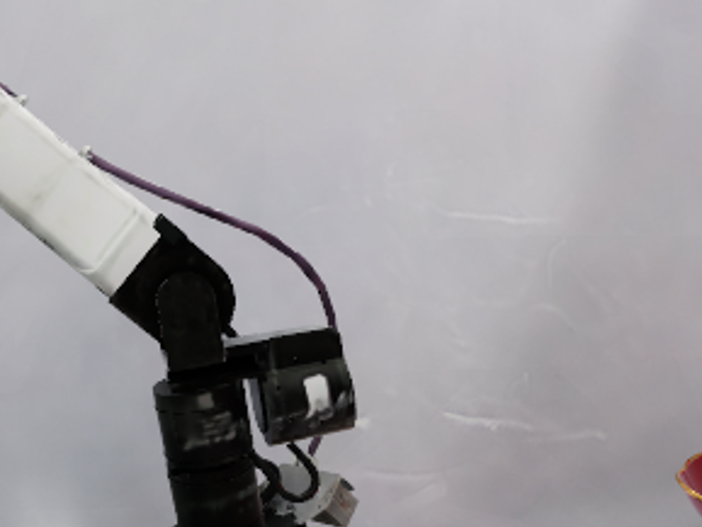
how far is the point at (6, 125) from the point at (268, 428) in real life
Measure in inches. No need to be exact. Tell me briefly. That's roughly 10 inches.
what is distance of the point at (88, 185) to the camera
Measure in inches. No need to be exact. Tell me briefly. Estimated at 17 inches.
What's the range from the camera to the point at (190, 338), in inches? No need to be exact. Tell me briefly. About 17 inches.
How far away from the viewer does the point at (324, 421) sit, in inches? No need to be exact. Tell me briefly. Somewhere near 18 inches.
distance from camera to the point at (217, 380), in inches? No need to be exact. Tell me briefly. It's about 18 inches away.
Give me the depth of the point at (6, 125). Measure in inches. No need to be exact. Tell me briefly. 16 inches or so.
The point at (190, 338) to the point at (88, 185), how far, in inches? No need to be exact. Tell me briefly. Around 4 inches, point to point.
